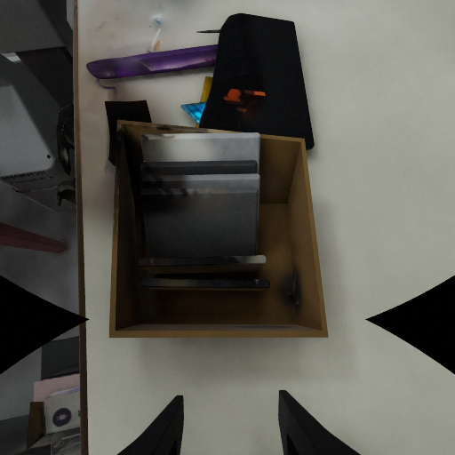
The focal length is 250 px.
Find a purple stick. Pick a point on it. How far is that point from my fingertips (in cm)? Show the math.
Where the fingertips would meet: pixel (230, 406), depth ≈ 10.9 cm
Purple stick: pixel (203, 57), depth ≈ 23.1 cm
Forward = object depth - fingertip depth = 23.1 - 10.9 = 12.2 cm
Right of the fingertips ≈ -2.3 cm
Down from the fingertips ≈ -23.2 cm
Straight-line distance = sqrt(forward^2 + right^2 + down^2) = sqrt(12.2^2 + (-2.3)^2 + (-23.2)^2) = 26.3 cm
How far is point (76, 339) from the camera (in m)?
0.727
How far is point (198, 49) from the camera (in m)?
0.235
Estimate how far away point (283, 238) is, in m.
0.189
